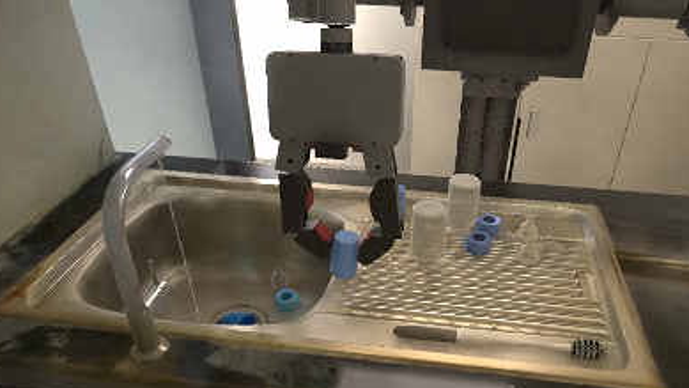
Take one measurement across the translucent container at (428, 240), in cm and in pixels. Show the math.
Physical size ≈ 11.1 cm
Opposite edges: (428, 200), (428, 267)
Size in pixels = 267 - 200 = 67 px
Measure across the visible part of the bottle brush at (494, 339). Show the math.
Physical size ≈ 28.7 cm
Opposite edges: (393, 330), (607, 351)
Size in pixels = sqrt((607 - 393)^2 + (351 - 330)^2) = 215 px
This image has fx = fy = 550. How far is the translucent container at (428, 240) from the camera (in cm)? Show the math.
Depth = focal length * physical size / size in pixels = 550 * 11.1 / 67 = 91.1 cm
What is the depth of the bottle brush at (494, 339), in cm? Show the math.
Depth = focal length * physical size / size in pixels = 550 * 28.7 / 215 = 73.4 cm
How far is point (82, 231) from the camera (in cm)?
94.1
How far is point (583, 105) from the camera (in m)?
2.339
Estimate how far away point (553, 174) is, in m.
2.540
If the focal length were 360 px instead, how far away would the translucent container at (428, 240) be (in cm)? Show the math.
Depth = focal length * physical size / size in pixels = 360 * 11.1 / 67 = 59.6 cm
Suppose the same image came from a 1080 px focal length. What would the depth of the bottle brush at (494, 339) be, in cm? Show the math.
Depth = focal length * physical size / size in pixels = 1080 * 28.7 / 215 = 144.2 cm
